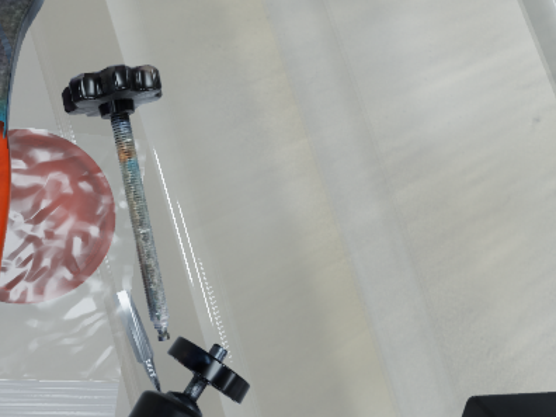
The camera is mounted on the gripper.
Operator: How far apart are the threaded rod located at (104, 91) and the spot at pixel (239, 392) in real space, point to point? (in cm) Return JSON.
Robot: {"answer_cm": 10.8}
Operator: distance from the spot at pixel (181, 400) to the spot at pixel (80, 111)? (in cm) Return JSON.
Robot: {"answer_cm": 10.7}
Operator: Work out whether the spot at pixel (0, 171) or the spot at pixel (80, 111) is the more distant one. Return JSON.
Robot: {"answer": "spot at pixel (80, 111)"}
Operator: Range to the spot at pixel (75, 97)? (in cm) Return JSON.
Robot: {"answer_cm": 16.7}
